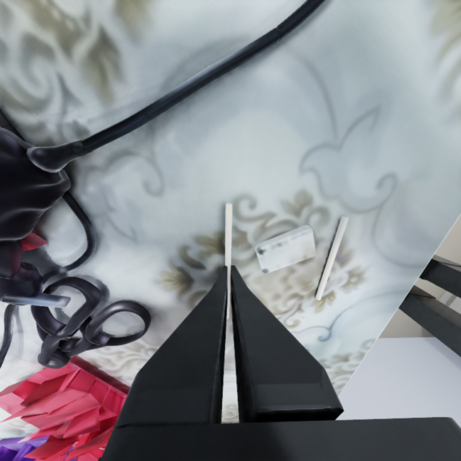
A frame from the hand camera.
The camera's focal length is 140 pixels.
[request] Which direction, left or right, aligns the end effector with the black cord at (304, 14)?
[reply] right
[request] To grab the thin off-white stick at (333, 250), do I steer left or right?
[reply] right
[request] With 4 cm more along my pointing direction, would I still be short of the black cord at (304, 14)? Answer yes or no.
[reply] no
[request] up or down, tool frame, gripper line to the black cord at (304, 14), how far
Answer in centimetres. Count down as positive.
[reply] -13.3
